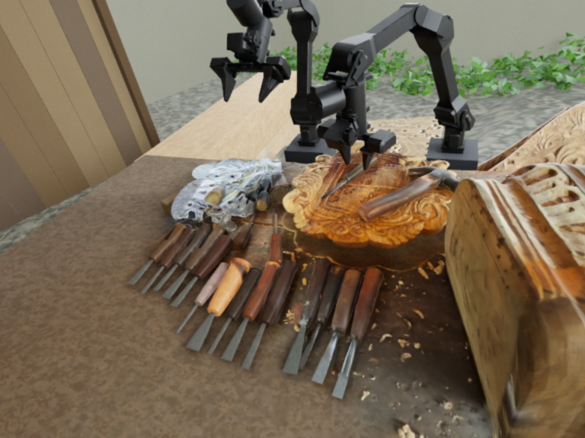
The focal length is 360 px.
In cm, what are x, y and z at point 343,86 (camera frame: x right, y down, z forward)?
(10.3, -27.1, 72.8)

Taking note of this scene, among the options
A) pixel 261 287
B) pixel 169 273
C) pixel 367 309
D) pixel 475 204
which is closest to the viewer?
pixel 475 204

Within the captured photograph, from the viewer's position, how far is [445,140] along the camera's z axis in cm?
104.7

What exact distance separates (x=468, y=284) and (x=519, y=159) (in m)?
1.268

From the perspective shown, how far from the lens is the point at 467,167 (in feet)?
3.334

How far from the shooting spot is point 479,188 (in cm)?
51.0

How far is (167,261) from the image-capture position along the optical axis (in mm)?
798

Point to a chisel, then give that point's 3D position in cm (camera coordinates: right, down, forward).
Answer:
(217,300), at (-13.9, 15.2, 67.0)

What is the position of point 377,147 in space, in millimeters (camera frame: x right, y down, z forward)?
(179, -151, 753)

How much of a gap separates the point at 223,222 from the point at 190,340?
0.332 meters

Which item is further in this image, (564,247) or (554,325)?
(564,247)

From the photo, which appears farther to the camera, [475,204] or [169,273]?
[169,273]

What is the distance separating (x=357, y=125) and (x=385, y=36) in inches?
7.14

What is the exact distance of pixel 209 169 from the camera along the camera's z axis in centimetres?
114.4

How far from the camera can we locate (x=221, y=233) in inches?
33.10

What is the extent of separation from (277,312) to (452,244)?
32.1 centimetres

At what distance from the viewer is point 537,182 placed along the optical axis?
0.502 metres

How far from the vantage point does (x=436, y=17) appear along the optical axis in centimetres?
75.4

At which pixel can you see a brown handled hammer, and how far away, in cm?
[409, 193], 75.0 cm
